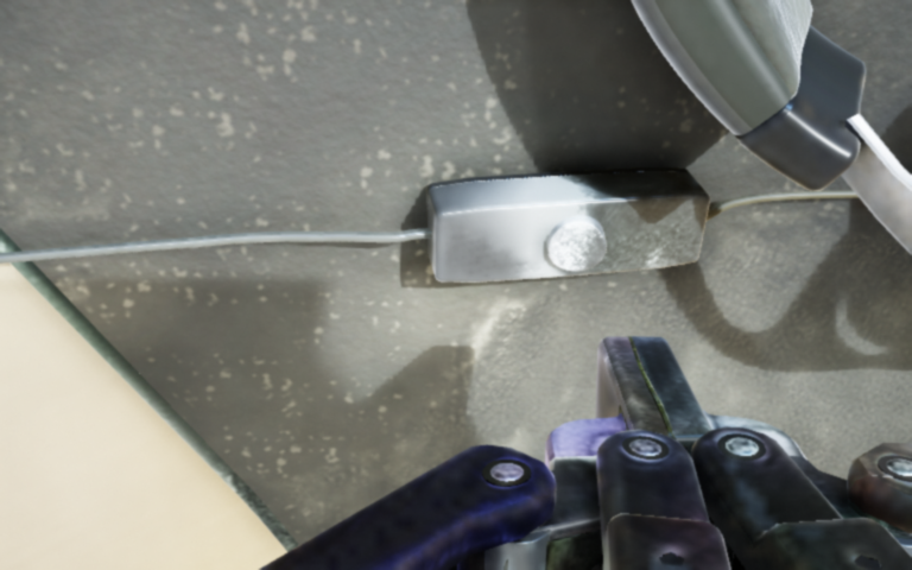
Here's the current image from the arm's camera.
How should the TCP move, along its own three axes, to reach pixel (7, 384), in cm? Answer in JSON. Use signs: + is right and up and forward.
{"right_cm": -13.0, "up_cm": -2.0, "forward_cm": 4.0}
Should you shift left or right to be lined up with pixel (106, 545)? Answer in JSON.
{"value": "left"}
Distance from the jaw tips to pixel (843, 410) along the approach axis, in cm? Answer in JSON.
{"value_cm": 6.8}
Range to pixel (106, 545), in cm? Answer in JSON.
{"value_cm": 24.7}
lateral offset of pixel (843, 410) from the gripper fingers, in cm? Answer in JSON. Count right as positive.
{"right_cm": 6.9}
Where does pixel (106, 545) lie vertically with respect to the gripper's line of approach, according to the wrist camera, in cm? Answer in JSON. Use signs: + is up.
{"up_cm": -7.3}
